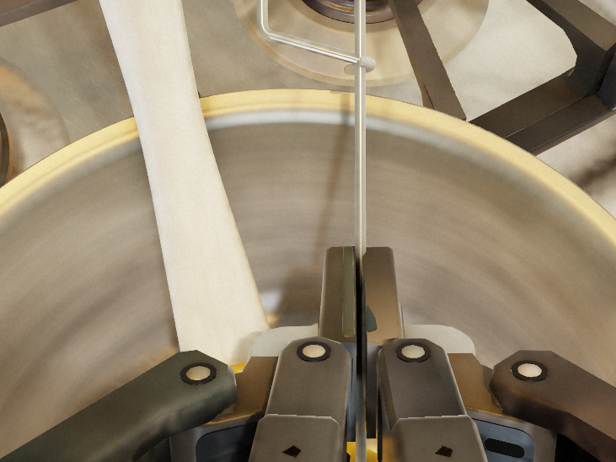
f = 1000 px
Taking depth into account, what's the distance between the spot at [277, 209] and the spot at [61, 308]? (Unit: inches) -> Somewhere around 2.3 inches.
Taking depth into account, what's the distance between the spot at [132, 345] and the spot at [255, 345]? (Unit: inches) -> Somewhere around 4.9 inches.
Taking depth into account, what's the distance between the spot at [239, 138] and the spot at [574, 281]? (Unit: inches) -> Somewhere around 3.3 inches.
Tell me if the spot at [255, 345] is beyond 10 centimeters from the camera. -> Yes.
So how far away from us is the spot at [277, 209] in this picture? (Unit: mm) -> The camera is 260 millimeters from the spot at [277, 209].
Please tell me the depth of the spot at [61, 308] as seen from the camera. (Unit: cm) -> Depth: 25.2 centimeters.
